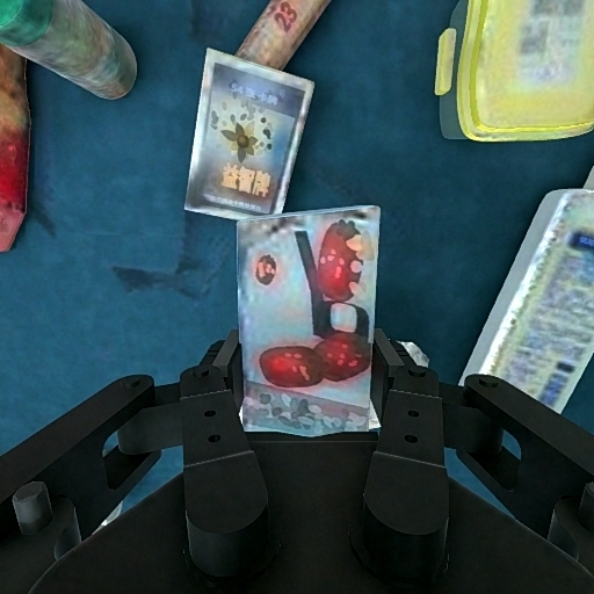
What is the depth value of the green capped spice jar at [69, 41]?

~0.171 meters

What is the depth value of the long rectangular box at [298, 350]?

~0.133 meters

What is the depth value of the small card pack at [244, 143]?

~0.214 meters

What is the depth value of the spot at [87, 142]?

~0.248 meters

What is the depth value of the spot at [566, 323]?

~0.247 meters

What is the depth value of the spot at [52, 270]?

~0.272 meters

